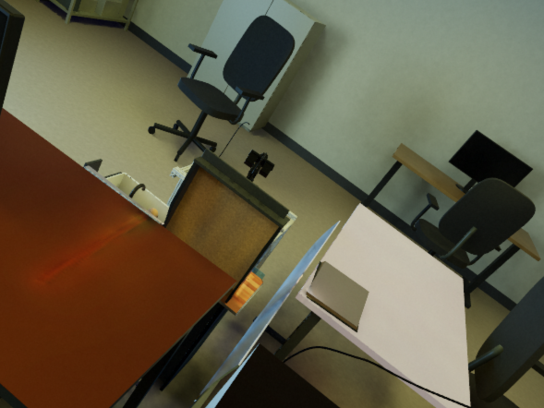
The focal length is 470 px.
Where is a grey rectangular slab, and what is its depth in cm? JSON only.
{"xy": [334, 299], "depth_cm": 166.1}
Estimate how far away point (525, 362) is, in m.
1.772
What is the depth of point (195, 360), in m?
2.146
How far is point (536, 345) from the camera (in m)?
1.763
